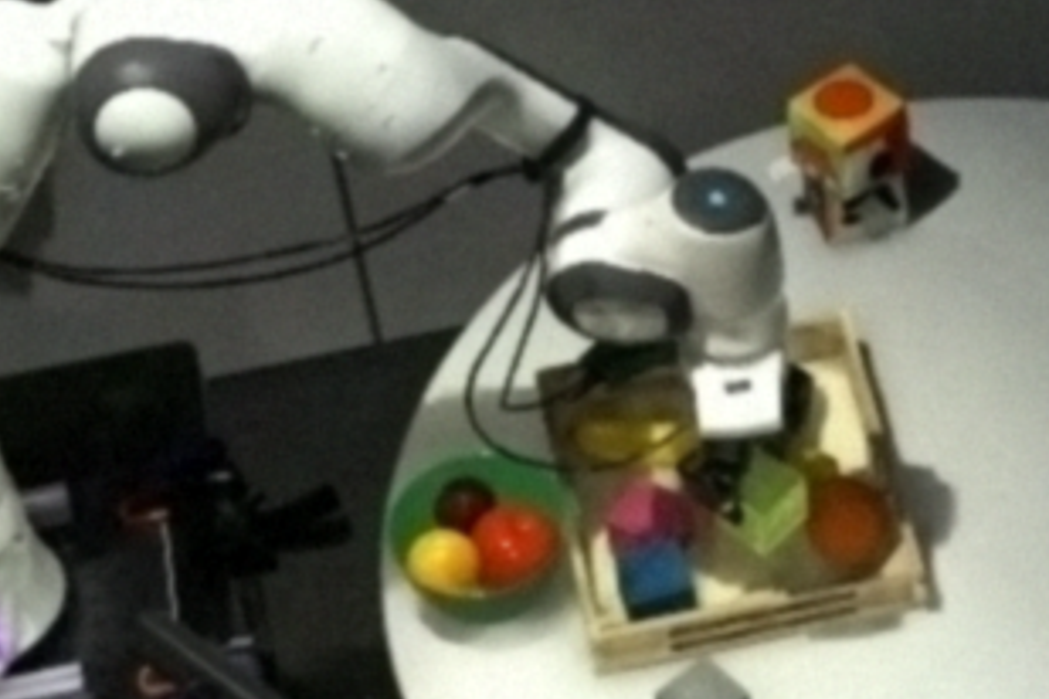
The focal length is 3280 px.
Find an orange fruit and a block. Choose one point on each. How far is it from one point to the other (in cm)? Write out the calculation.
Orange fruit: at (857, 534), depth: about 270.8 cm
Block: at (836, 137), depth: about 288.2 cm
Offset across the image: about 33.7 cm
Depth offset = 288.2 - 270.8 = 17.4 cm
Total distance = sqrt(offset across the image^2 + depth offset^2) = sqrt(33.7^2 + 17.4^2) = 37.9 cm
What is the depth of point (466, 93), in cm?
236.7
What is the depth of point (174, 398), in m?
2.89
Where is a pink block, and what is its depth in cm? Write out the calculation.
Position in the image: (663, 514)
Edges: (604, 518), (692, 514)
Apparent size = sqrt((692 - 604)^2 + (518 - 514)^2) = 88 px
Physical size: about 7.3 cm
Distance from the camera = focal length * physical size / apparent size = 3280 * 7.3 / 88 = 272.1 cm
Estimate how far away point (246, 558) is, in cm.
282.8
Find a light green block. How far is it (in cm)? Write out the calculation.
Position in the image: (775, 510)
Edges: (743, 539), (790, 468)
Apparent size = sqrt((790 - 743)^2 + (539 - 468)^2) = 85 px
Physical size: about 6.9 cm
Distance from the camera = focal length * physical size / apparent size = 3280 * 6.9 / 85 = 266.3 cm
